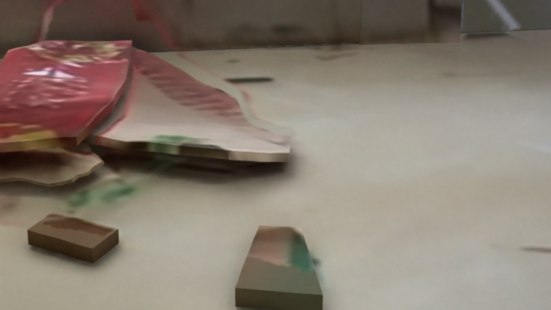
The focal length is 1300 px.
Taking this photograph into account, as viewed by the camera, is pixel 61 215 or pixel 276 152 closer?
pixel 61 215

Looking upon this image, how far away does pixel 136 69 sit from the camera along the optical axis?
1.560 feet

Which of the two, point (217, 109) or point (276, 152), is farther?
point (217, 109)

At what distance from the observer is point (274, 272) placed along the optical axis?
1.099 ft

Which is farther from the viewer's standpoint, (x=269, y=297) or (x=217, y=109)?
(x=217, y=109)

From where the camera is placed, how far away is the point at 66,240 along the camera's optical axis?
352mm

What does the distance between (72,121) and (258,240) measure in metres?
0.08

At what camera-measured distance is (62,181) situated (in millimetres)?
386

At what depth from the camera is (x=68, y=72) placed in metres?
0.45

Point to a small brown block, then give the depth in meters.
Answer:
(88, 237), 0.354 meters

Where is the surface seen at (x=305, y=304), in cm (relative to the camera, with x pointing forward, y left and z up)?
(32.7, -0.8, -3.8)

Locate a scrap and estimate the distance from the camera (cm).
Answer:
(290,276), 33.4 cm

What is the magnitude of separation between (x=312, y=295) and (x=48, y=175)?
0.10m

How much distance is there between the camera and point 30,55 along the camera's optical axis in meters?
0.46

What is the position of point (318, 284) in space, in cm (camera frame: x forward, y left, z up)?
(33.0, -1.1, -3.3)

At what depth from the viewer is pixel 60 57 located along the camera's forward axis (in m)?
0.47

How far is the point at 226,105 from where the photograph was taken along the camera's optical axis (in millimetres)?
448

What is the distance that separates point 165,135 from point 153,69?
76 millimetres

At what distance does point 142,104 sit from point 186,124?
0.078 ft
